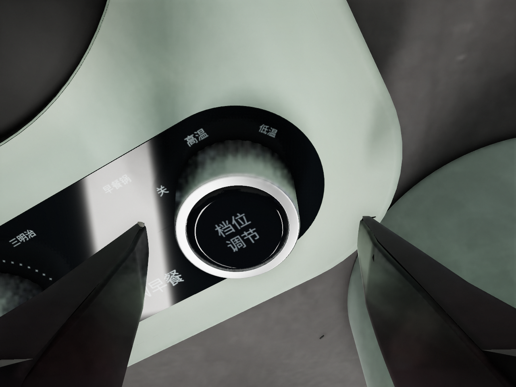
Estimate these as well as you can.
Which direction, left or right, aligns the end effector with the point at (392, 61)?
Right
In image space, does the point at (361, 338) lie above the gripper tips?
No
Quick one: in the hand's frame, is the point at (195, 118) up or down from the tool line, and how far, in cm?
2.6cm up
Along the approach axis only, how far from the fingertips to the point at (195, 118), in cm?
Approximately 2.1cm
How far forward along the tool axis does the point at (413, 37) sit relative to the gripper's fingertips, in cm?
Approximately 7.8cm
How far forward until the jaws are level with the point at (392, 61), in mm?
Approximately 78mm
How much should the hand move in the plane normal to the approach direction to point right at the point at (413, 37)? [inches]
2.4in right, 1.3in up
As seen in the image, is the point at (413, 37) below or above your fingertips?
Above
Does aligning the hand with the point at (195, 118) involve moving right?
No
